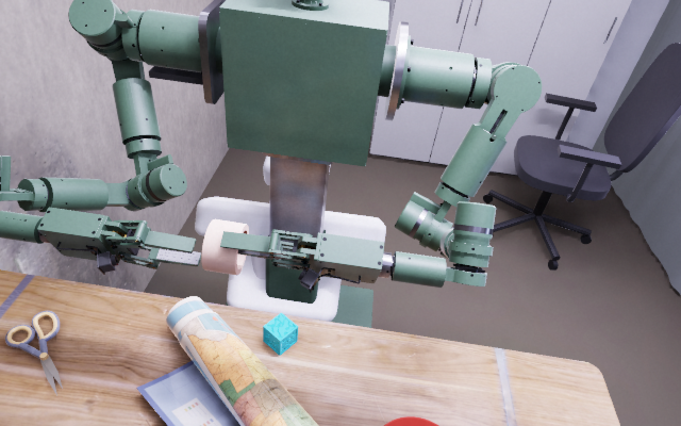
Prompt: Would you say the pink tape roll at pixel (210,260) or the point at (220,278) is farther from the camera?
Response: point at (220,278)

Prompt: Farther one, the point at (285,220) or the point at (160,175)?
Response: point at (285,220)

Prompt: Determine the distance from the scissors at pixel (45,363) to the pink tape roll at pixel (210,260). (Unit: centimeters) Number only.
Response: 46.6

